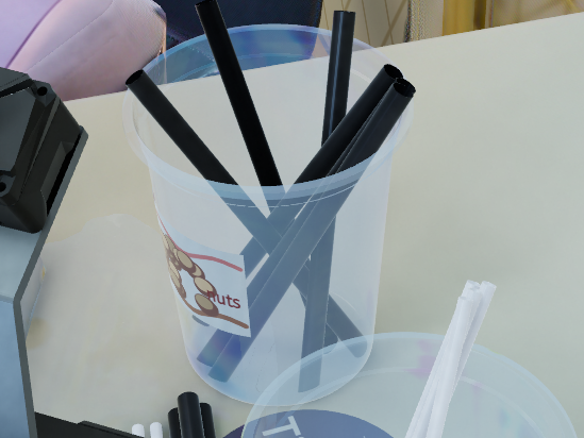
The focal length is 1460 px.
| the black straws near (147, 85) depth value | 705 mm |
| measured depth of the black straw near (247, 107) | 751 mm |
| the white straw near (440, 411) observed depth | 580 mm |
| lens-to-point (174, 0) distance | 1315 mm |
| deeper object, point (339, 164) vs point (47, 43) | point (47, 43) |
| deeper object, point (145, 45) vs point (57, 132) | point (145, 45) |
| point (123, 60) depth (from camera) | 1069 mm |
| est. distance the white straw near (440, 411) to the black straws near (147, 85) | 229 mm |
